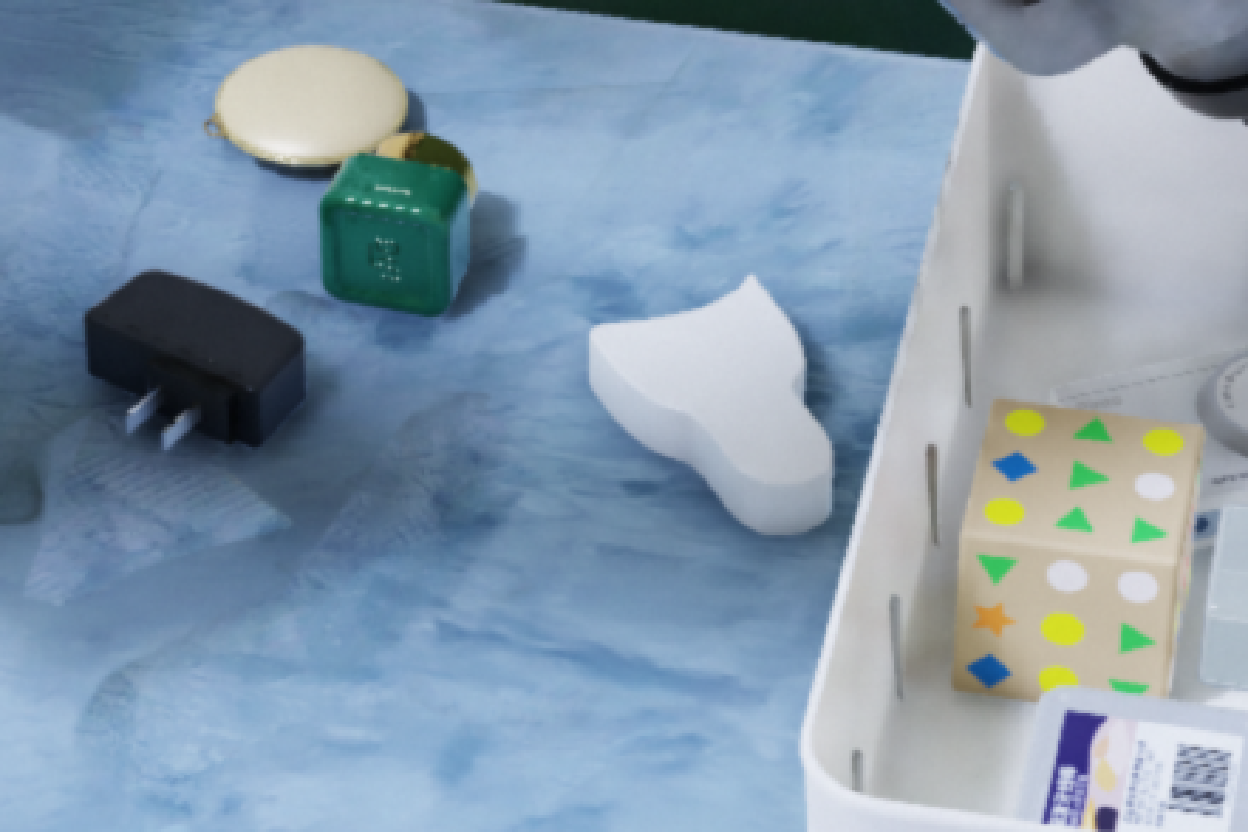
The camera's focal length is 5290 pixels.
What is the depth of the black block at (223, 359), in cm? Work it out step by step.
True size ~ 6.4 cm
Endpoints: (84, 359), (304, 359)
Size in the image = 304 - 84 = 220 px
Distance from the camera = focal length * true size / size in the image = 5290 * 6.4 / 220 = 153.9 cm
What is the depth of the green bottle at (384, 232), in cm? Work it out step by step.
True size ~ 4.5 cm
Endpoints: (320, 221), (469, 248)
Size in the image = sqrt((469 - 320)**2 + (248 - 221)**2) = 151 px
Distance from the camera = focal length * true size / size in the image = 5290 * 4.5 / 151 = 157.6 cm
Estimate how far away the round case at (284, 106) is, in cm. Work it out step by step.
True size ~ 5.7 cm
Endpoints: (215, 106), (406, 106)
Size in the image = 406 - 215 = 191 px
Distance from the camera = focal length * true size / size in the image = 5290 * 5.7 / 191 = 157.9 cm
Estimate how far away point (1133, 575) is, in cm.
133.8
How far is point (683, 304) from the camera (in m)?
1.508
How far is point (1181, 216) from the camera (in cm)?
148.9
